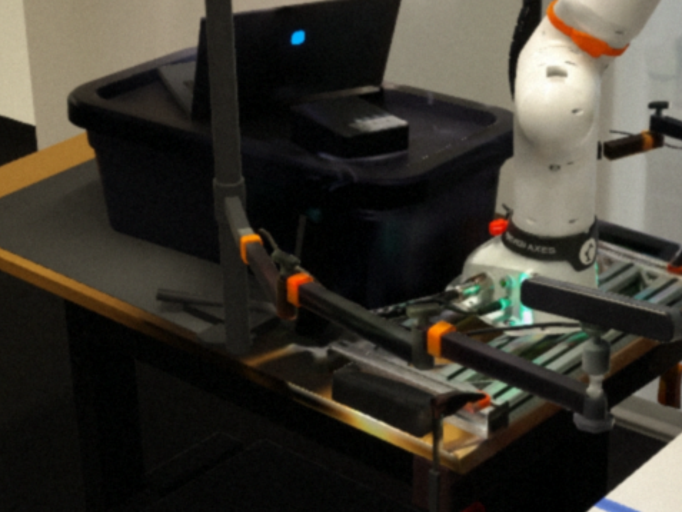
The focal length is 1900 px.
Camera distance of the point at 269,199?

2.76 m.

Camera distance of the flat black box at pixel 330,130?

2.70 m.

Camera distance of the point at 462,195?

2.79 m.

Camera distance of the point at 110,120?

2.86 m.

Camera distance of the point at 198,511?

3.34 m.

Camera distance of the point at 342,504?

3.35 m.

